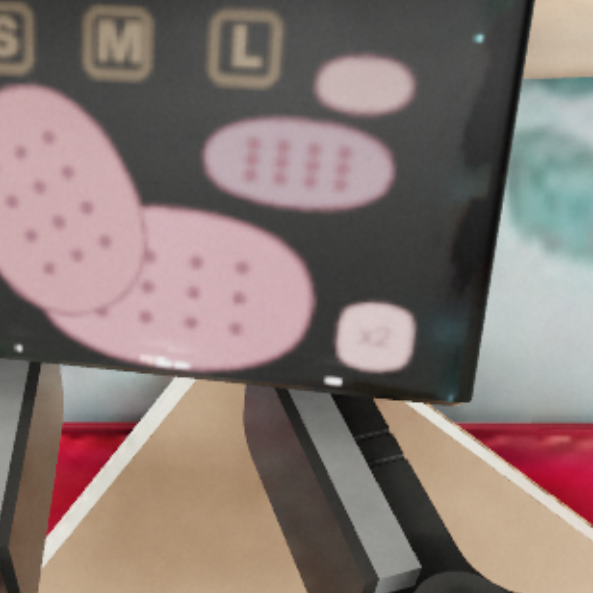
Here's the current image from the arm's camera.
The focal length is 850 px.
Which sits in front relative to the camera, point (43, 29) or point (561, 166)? Point (43, 29).
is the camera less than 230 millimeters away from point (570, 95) Yep.
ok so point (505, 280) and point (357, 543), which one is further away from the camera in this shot Point (505, 280).
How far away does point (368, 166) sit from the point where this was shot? Approximately 90 millimeters.
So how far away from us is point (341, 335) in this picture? Approximately 96 millimeters.
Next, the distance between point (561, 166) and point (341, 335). Approximately 100 millimeters.
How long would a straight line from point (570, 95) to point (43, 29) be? Approximately 119 millimeters.
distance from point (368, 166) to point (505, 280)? Approximately 102 millimeters.
